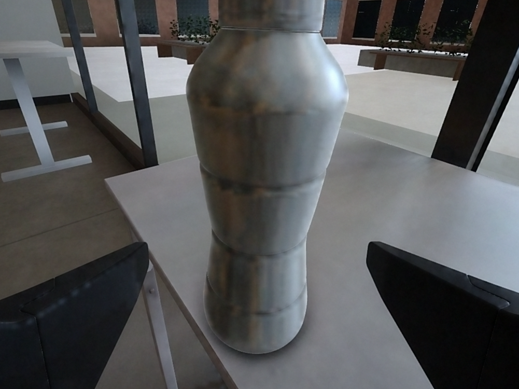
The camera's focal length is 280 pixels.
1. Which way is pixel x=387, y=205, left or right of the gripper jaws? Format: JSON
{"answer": "right"}
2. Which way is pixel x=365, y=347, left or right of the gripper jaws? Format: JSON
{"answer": "right"}
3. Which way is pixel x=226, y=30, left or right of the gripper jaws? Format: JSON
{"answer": "left"}
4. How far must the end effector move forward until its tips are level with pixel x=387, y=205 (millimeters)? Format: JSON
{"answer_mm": 174}
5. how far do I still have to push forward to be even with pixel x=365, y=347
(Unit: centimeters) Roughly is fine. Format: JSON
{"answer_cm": 3}
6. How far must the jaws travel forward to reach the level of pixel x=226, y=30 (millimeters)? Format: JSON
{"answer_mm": 7}
